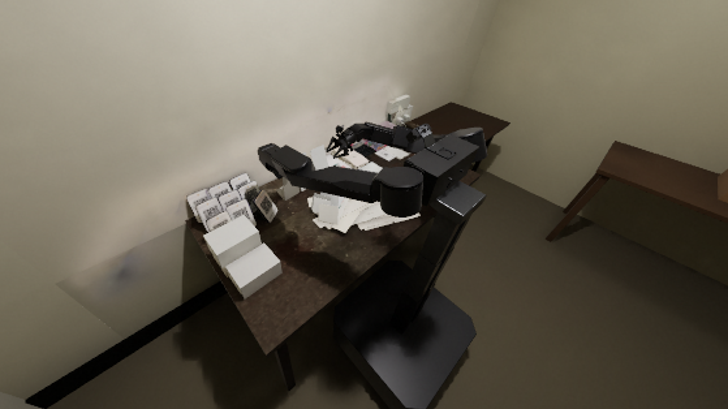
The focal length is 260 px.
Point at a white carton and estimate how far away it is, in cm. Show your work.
Location: (229, 236)
Endpoints: (224, 224), (243, 255)
Span in pixels = √((243 - 224)² + (255 - 224)²) = 36 px
Actual span ≈ 14.8 cm
Distance from the camera = focal length × actual span / span in pixels = 260 × 14.8 / 36 = 106.9 cm
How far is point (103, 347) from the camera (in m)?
1.365
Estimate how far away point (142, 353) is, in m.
1.503
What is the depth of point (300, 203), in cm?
142.1
